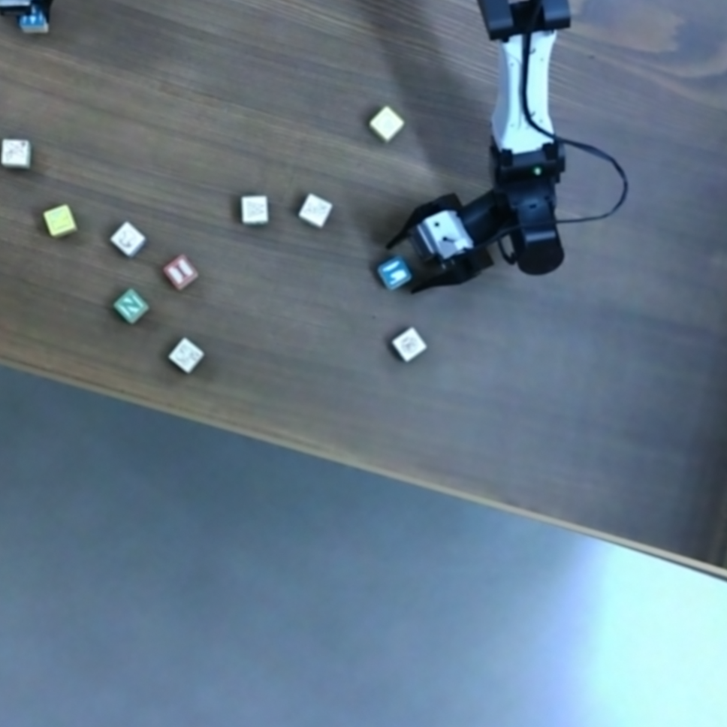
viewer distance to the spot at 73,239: 2.53 meters.
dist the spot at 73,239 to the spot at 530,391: 0.60 meters.
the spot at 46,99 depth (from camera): 2.54 meters.
